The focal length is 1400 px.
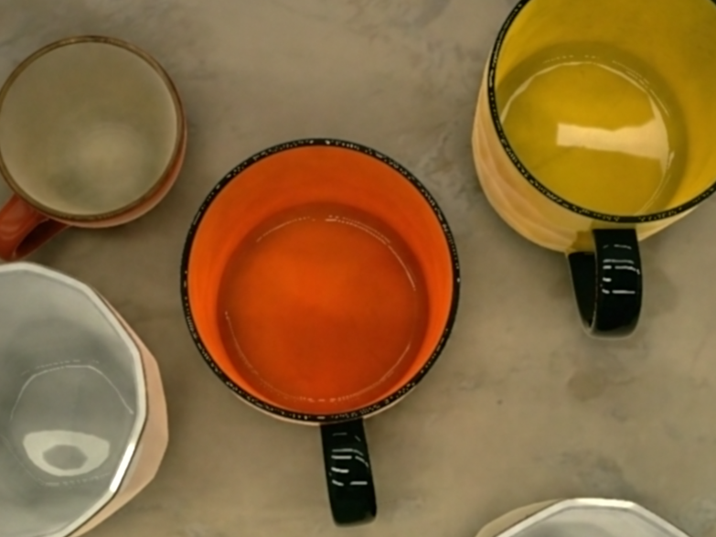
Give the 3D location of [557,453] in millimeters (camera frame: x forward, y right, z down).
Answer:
(520, 74, 69)

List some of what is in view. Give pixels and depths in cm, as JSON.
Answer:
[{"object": "small red orange cup", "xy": [87, 94], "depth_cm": 51.7}, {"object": "light pink cup", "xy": [0, 458], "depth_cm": 50.4}, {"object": "yellow cup", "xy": [644, 82], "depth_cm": 53.3}]

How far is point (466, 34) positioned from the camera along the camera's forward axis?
544 millimetres

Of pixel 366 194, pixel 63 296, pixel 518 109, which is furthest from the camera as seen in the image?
pixel 518 109

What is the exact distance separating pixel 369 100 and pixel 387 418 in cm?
12.2

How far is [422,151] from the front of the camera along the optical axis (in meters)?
0.54

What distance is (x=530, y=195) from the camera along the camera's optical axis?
1.496 ft

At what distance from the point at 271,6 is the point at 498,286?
0.14 m

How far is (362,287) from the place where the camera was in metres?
0.52

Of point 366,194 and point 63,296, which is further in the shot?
point 366,194

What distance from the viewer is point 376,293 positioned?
1.704ft

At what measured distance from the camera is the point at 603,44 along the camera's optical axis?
529 millimetres

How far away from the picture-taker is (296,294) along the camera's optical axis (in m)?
0.52

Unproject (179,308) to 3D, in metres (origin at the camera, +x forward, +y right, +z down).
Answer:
(0.526, -0.067, 0.015)

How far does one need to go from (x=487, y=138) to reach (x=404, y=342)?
91 mm

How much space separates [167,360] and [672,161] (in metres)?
0.20

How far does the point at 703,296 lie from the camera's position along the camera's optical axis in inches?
20.84

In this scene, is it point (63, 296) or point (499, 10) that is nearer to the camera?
point (63, 296)
